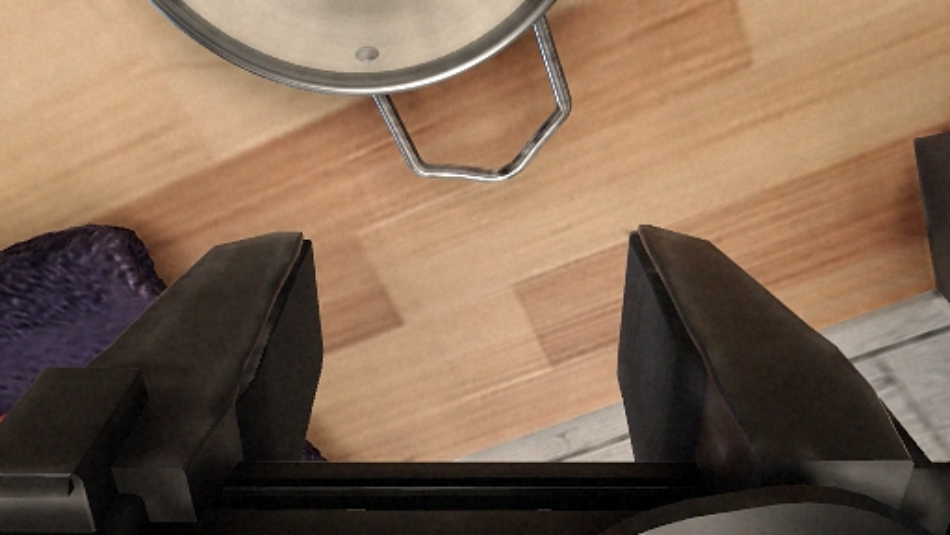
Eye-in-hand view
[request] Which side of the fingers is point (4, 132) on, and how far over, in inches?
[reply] Maybe 4.4 inches left.
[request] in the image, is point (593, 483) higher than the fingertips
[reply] No.
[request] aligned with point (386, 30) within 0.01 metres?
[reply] no
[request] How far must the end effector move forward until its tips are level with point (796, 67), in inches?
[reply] Approximately 3.4 inches.
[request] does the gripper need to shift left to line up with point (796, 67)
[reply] no
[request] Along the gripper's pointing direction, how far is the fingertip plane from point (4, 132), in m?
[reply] 0.085 metres more.
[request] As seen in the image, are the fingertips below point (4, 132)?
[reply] Yes.
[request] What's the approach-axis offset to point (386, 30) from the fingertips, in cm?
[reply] Estimated 7.1 centimetres.
